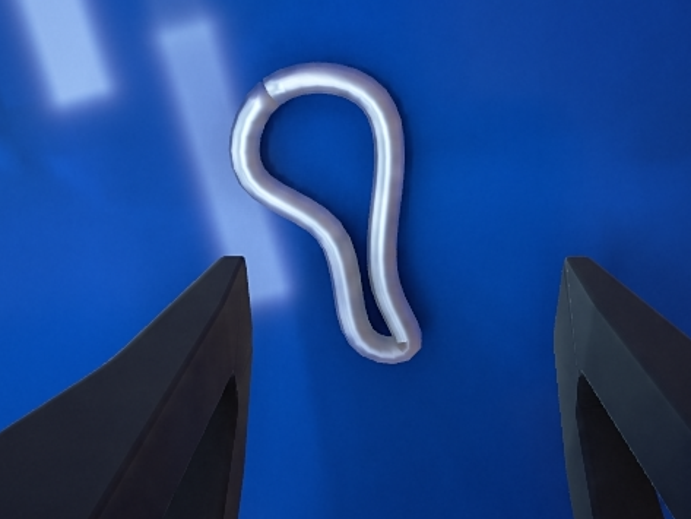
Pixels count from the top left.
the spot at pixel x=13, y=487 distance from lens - 2.8 in
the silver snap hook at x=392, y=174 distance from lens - 5.5 in
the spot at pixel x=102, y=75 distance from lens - 5.5 in
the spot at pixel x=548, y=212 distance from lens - 5.7 in
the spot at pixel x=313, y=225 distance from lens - 5.6 in
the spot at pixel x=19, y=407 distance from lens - 6.1 in
